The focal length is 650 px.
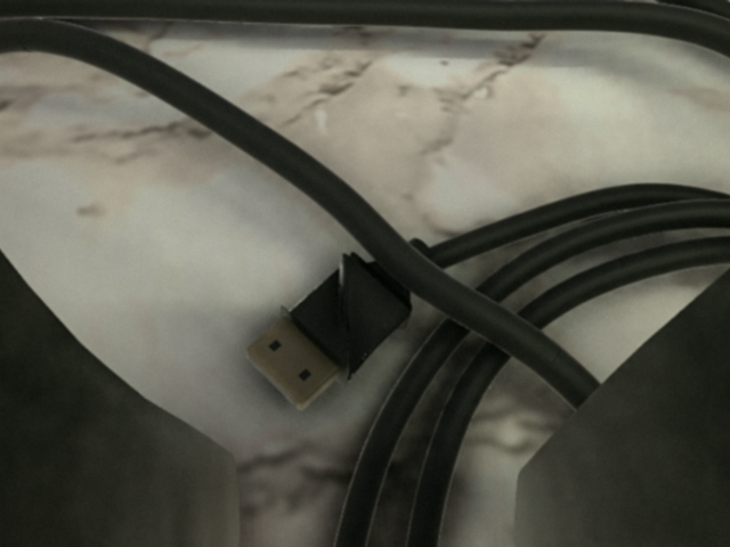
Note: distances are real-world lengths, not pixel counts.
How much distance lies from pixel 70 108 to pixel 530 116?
0.10 m

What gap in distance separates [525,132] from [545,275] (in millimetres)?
33

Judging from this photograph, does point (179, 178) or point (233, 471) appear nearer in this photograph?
point (233, 471)

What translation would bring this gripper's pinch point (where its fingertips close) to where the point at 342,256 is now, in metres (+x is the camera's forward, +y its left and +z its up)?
(0.021, 0.006, 0.029)

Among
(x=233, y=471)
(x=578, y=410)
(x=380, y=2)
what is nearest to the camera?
(x=578, y=410)

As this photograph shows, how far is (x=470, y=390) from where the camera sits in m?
0.11

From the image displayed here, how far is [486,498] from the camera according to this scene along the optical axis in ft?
0.37

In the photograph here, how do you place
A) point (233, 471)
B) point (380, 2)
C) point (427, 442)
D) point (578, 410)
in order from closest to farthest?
point (578, 410) < point (233, 471) < point (427, 442) < point (380, 2)

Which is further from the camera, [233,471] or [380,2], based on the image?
[380,2]

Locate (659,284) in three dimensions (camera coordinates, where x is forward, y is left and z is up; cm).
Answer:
(12.7, -5.8, -0.2)

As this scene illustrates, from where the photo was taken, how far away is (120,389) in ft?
0.19

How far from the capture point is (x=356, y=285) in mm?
117

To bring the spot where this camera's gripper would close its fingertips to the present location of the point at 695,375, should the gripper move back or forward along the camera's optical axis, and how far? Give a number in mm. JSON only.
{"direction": "back", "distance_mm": 54}

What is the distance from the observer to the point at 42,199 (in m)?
0.14

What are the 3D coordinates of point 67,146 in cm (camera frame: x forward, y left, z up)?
(14.2, 6.3, 2.7)

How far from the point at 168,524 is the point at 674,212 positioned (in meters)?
0.10

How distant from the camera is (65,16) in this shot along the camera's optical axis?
15.0 centimetres

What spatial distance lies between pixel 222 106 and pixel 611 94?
3.35 inches

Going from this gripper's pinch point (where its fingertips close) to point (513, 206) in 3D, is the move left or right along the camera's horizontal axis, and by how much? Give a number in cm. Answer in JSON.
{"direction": "right", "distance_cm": 2.9}

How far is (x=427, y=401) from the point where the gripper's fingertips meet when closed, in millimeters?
24

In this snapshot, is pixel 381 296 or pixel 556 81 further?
pixel 556 81

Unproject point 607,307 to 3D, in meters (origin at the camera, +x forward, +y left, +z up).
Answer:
(0.126, -0.047, -0.007)

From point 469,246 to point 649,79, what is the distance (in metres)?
0.06

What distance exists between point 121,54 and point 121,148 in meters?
0.03

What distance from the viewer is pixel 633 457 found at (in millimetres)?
54

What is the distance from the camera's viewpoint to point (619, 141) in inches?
5.47

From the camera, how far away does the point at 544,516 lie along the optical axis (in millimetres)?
83
